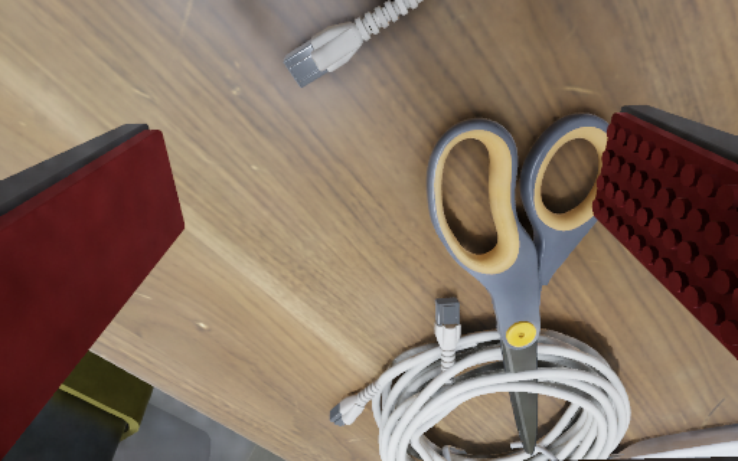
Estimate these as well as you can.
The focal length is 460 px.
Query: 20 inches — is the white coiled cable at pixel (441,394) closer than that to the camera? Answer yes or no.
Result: yes
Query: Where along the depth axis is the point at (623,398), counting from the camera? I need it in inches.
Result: about 10.7 inches
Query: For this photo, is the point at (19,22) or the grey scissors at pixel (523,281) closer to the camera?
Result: the point at (19,22)
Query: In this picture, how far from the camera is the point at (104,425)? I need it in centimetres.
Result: about 39.1 centimetres
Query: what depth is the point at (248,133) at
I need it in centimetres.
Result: about 19.2 centimetres
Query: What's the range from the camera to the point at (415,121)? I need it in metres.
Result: about 0.193 metres
